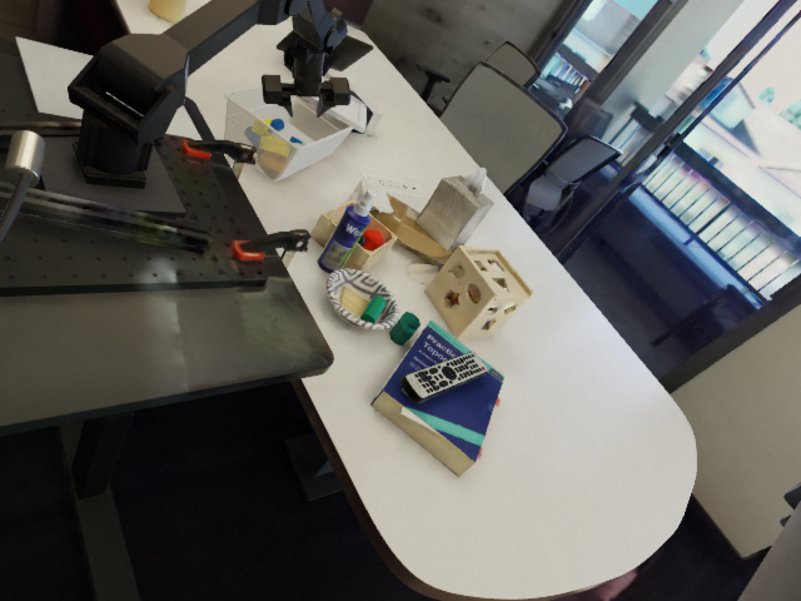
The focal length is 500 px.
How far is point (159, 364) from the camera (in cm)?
49.4
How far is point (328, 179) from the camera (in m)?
1.248
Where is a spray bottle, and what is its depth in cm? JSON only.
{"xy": [339, 239], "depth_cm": 93.5}
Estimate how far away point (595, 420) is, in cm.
111.6
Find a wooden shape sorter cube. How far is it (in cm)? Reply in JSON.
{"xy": [464, 262], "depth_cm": 102.8}
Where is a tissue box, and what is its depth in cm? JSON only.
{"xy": [461, 212], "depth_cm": 113.7}
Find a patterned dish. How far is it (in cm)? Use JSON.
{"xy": [391, 312], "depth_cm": 95.2}
